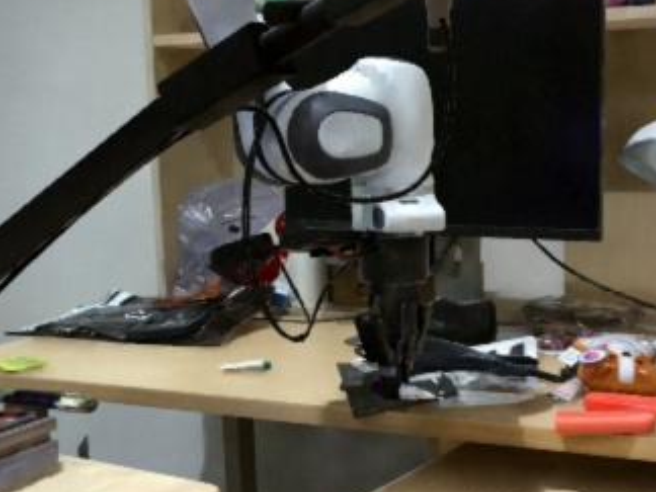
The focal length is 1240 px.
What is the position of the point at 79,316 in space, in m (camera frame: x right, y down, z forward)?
(-0.415, 0.119, 2.091)

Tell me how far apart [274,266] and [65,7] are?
804 mm

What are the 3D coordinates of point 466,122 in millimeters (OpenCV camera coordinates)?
(201, -178, 1798)

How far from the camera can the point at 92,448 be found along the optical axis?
2.754 meters

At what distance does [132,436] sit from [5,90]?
80.4cm

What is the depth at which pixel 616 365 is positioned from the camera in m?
1.457

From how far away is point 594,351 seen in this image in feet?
4.820

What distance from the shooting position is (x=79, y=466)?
3.452 feet

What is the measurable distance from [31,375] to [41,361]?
53mm

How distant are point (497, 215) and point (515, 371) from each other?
0.359 m

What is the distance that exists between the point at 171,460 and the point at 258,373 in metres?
1.040

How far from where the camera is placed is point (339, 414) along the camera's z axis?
1.467 m

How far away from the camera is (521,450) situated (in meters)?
1.521

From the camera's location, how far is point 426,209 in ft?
4.107

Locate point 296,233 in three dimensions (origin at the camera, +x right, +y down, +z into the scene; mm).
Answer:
(-33, -12, 1306)

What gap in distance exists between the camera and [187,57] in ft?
7.643

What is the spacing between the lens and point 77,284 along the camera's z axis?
107.11 inches
